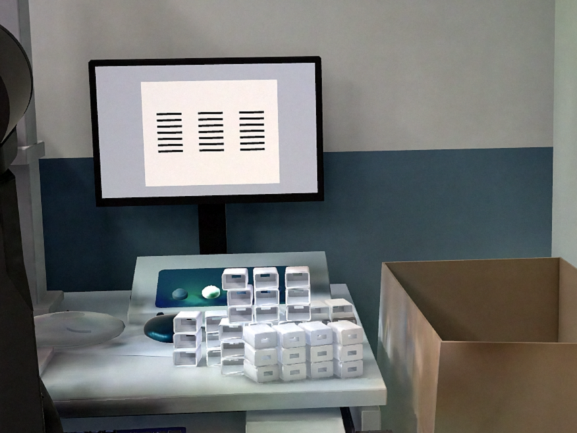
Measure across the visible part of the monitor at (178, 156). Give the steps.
Physical size ~ 41.0 cm
Edges: (93, 158), (323, 154)
Apparent size = sqrt((323 - 93)**2 + (158 - 154)**2) = 230 px
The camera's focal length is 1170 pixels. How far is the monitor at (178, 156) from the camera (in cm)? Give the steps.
Distance from the camera = focal length * physical size / apparent size = 1170 * 41.0 / 230 = 208.6 cm
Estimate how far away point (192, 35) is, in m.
2.166
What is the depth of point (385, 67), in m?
2.203
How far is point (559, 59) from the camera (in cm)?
218.5
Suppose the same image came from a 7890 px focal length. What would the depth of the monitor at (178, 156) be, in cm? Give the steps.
Distance from the camera = focal length * physical size / apparent size = 7890 * 41.0 / 230 = 1406.5 cm
